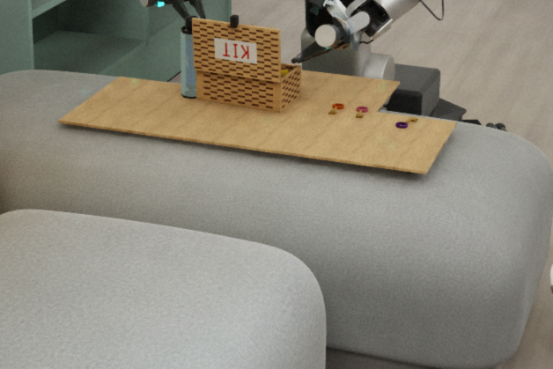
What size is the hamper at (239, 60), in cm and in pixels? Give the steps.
Real size ≈ 22.6 cm
Edge pixels: (180, 51), (301, 70)
Size in pixels = √((301 − 180)² + (70 − 51)²) = 122 px
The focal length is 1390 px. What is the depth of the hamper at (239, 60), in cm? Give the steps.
Depth = focal length × real size / size in pixels = 1390 × 22.6 / 122 = 257.5 cm
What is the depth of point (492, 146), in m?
2.478
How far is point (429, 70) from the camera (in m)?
3.272
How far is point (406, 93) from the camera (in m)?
3.130
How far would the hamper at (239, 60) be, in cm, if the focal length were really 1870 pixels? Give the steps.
Depth = focal length × real size / size in pixels = 1870 × 22.6 / 122 = 346.4 cm
